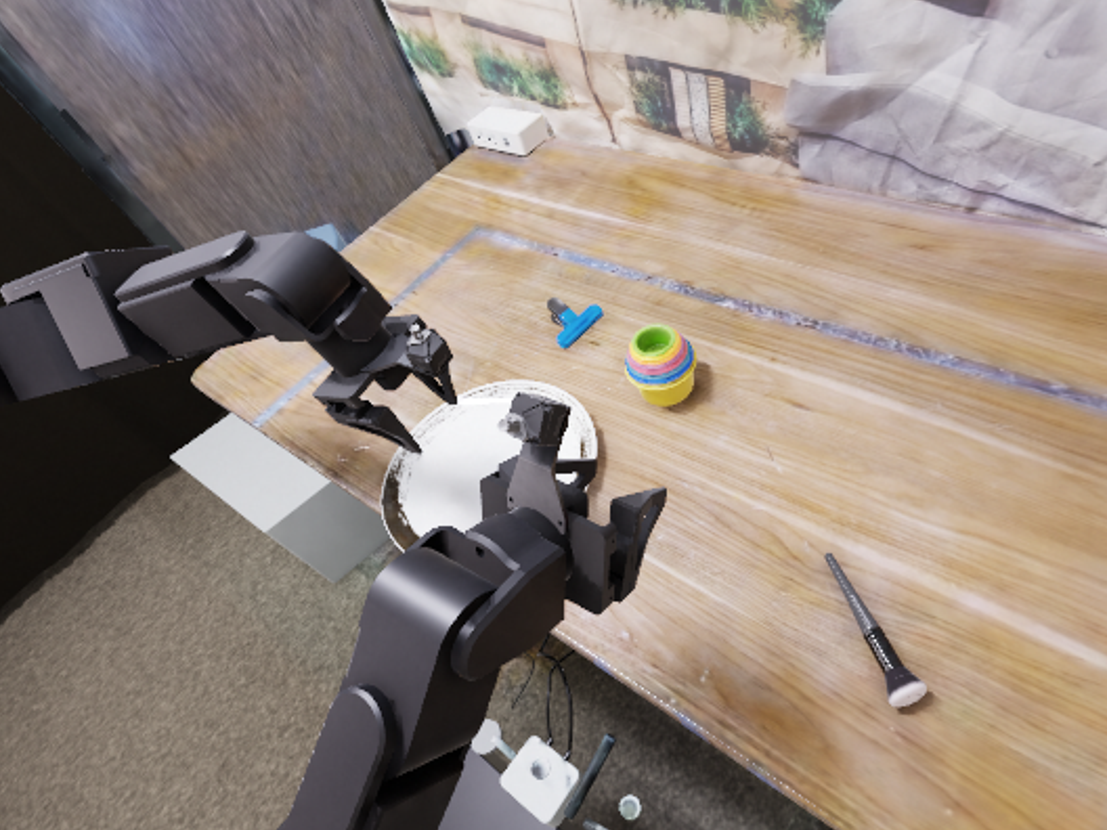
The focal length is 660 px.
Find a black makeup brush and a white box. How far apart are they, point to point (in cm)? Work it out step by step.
Black makeup brush: pixel (908, 682), depth ≈ 52.2 cm
White box: pixel (500, 124), depth ≈ 121.3 cm
Difference in the image plane ≈ 90.7 cm
Depth difference = 121.3 − 52.2 = 69.1 cm
Distance = √(difference in the image plane² + depth difference²) = √(90.7² + 69.1²) = 114.0 cm
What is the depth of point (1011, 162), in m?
0.79
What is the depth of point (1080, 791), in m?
0.48
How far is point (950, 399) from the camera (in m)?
0.70
